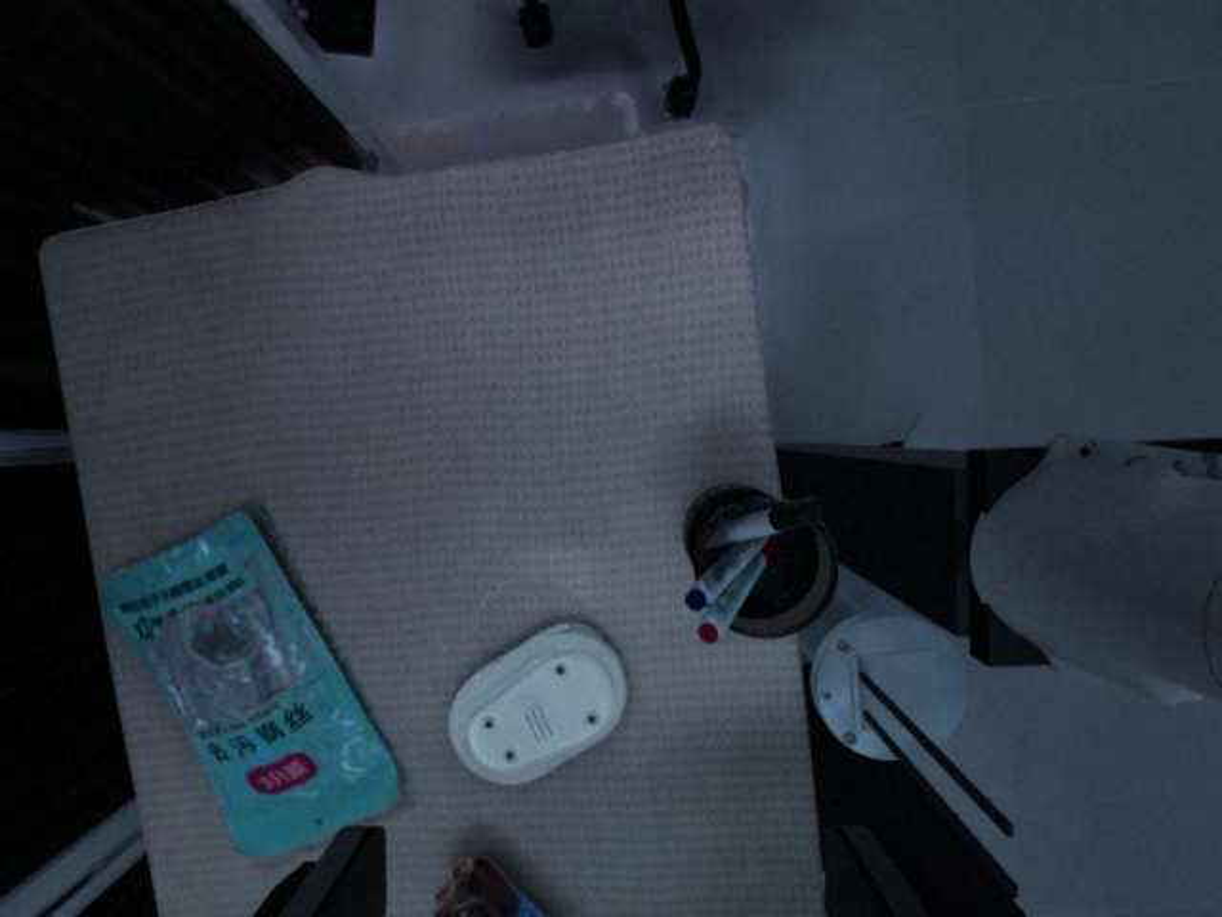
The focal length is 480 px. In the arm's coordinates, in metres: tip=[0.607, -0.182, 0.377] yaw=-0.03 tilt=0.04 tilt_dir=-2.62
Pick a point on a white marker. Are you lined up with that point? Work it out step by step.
White marker: at (741, 554)
Going straight down, the gripper lands at: (623, 534)
Error right in the picture ≈ 0.079 m
Error up in the picture ≈ 0.003 m
Picture right, in the arm's axes = (cos(yaw), sin(yaw)) = (cos(-0.03), sin(-0.03)) = (1.000, -0.030)
Picture up, in the arm's axes = (-sin(yaw), cos(yaw)) = (0.030, 1.000)
Move = error right · picture right + error up · picture up = 0.079 · (1.000, -0.030) + 0.003 · (0.030, 1.000) = (0.079, 0.001) m
New position = tip + move = (0.607, -0.182) + (0.079, 0.001) = (0.686, -0.181) m
Distance to move = √(0.079² + 0.001²) = 0.079 m
Lined up (within 0.02 m)? 0.079 ≥ 0.02, so no
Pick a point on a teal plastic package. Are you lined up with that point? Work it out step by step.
Teal plastic package: at (277, 686)
Going straight down, the gripper lands at: (623, 534)
Error right in the picture ≈ -0.281 m
Error up in the picture ≈ -0.122 m
Picture right, in the arm's axes = (cos(yaw), sin(yaw)) = (cos(-0.03), sin(-0.03)) = (1.000, -0.030)
Picture up, in the arm's axes = (-sin(yaw), cos(yaw)) = (0.030, 1.000)
Move = error right · picture right + error up · picture up = -0.281 · (1.000, -0.030) + (-0.122) · (0.030, 1.000) = (-0.285, -0.114) m
New position = tip + move = (0.607, -0.182) + (-0.285, -0.114) = (0.322, -0.296) m
Distance to move = √((-0.285)² + (-0.114)²) = 0.307 m
Lined up (within 0.02 m)? 0.307 ≥ 0.02, so no
